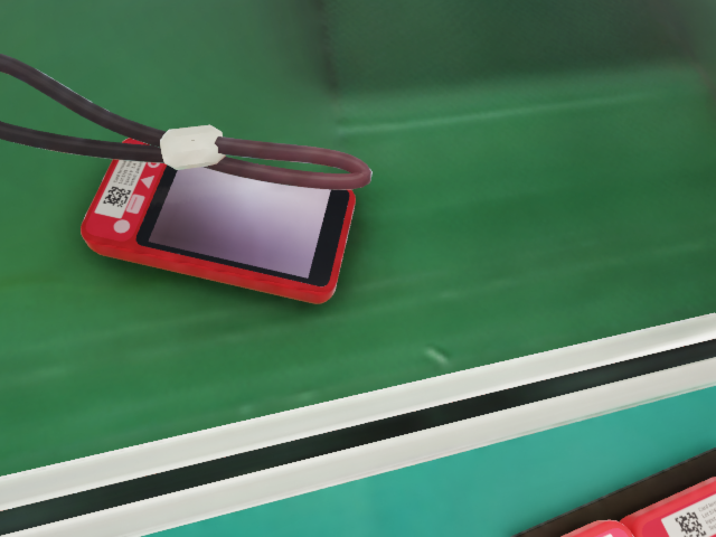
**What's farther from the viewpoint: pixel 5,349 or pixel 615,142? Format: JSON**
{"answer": "pixel 615,142"}

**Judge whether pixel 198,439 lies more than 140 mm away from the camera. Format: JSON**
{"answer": true}

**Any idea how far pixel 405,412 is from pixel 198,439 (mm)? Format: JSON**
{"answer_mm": 92}

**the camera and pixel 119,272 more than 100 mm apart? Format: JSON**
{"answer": true}

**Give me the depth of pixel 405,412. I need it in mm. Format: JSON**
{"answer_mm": 256}

